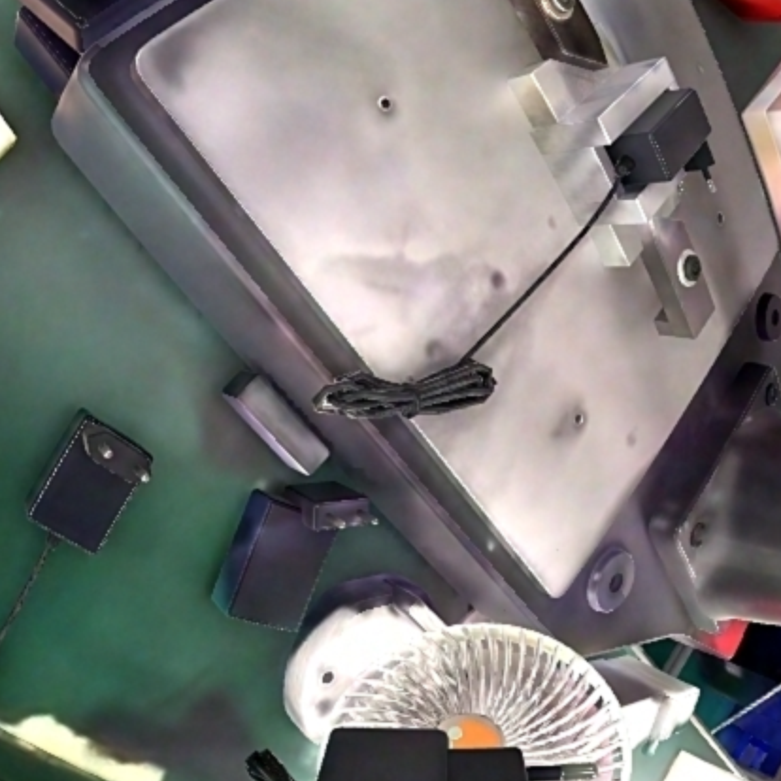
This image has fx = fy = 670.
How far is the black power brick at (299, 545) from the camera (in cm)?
36.1
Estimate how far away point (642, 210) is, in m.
0.292
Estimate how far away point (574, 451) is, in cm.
35.8
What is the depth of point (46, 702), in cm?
28.9
